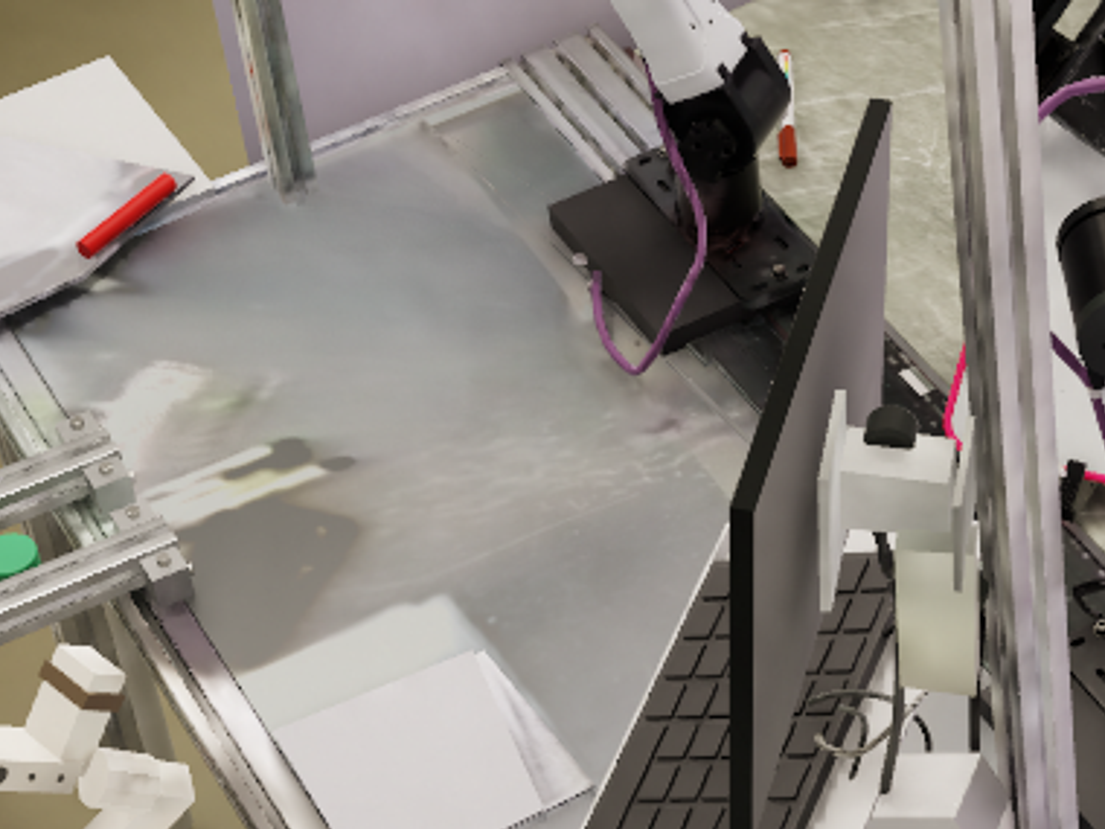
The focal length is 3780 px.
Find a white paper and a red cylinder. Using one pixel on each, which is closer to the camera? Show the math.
White paper: at (428, 734), depth ≈ 250.6 cm
Red cylinder: at (126, 210), depth ≈ 290.1 cm
Depths: 250.6 < 290.1
Closer: white paper
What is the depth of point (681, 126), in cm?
272.8
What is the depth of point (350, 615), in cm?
260.0
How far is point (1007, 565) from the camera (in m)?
1.80
